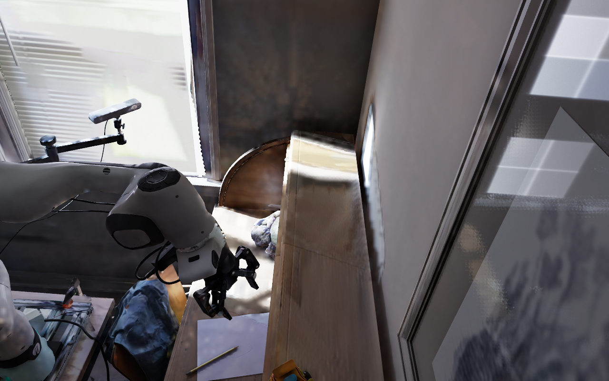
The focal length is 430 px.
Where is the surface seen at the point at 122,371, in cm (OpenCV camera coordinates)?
(-56.9, 56.4, 133.2)

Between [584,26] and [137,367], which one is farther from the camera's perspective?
[137,367]

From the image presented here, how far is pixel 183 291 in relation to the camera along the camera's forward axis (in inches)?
66.39

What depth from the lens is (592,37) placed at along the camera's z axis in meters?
0.356

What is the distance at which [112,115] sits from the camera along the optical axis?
1422mm

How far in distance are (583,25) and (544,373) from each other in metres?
0.308

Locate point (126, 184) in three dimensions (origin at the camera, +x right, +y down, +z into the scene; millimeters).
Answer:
(-348, -12, 837)

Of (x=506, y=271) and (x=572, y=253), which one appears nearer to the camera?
(x=572, y=253)

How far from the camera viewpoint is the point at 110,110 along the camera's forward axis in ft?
4.637

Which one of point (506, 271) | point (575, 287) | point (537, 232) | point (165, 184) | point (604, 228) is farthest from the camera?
point (165, 184)

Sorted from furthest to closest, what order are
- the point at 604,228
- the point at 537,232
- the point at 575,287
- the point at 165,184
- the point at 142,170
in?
the point at 142,170 → the point at 165,184 → the point at 537,232 → the point at 575,287 → the point at 604,228

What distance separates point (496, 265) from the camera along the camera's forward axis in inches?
19.21

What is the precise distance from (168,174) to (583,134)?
1.901 ft

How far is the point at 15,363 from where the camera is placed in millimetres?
1150

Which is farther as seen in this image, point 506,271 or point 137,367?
point 137,367

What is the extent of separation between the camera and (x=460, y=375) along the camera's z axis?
56.5 cm

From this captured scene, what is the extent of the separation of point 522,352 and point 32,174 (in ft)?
2.631

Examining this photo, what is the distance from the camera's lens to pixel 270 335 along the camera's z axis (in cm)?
102.1

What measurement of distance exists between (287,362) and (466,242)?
45.1 cm

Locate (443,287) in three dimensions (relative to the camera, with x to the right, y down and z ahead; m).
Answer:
(0.212, 0.149, 0.653)

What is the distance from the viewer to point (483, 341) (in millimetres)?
507

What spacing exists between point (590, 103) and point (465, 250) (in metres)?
0.275

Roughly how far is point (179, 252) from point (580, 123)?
24.98 inches
